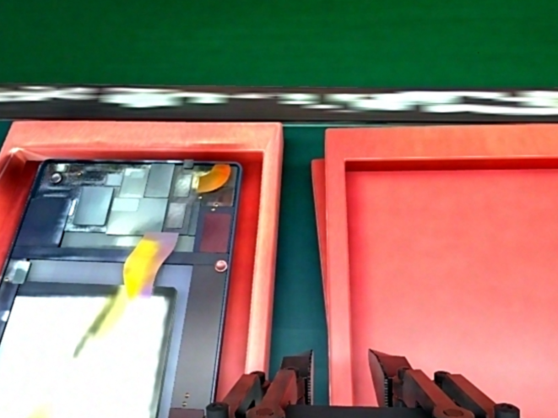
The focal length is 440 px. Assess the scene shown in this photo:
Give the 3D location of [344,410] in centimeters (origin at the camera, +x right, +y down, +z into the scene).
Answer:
(2.1, 6.3, 13.7)

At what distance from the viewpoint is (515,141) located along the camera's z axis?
0.962 feet

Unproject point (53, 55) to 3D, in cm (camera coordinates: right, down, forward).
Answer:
(-23.1, -15.8, 45.5)

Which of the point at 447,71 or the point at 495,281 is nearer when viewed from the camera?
the point at 495,281

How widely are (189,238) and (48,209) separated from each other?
116 millimetres

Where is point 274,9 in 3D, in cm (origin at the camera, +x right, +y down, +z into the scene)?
(-0.4, -21.0, 45.9)

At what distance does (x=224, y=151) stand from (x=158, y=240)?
0.280ft

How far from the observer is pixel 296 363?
0.621 feet

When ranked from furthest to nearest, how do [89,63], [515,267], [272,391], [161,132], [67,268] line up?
[89,63]
[161,132]
[67,268]
[515,267]
[272,391]

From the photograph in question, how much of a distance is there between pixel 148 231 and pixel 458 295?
0.723 ft

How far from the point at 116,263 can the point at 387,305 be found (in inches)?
7.74

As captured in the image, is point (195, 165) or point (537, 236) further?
point (195, 165)

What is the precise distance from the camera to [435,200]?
0.296 m

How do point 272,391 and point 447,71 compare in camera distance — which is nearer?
point 272,391

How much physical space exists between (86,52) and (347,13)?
0.889ft

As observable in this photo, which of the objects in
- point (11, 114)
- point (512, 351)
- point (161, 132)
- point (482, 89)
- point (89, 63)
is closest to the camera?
point (512, 351)

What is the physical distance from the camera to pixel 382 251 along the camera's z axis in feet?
0.930

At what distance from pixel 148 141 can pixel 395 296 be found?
225 mm

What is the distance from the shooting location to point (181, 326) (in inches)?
11.84

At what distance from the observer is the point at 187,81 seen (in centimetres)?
42.5

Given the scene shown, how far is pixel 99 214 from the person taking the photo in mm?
340

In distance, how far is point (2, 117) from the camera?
0.413 metres

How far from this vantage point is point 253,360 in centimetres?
27.4
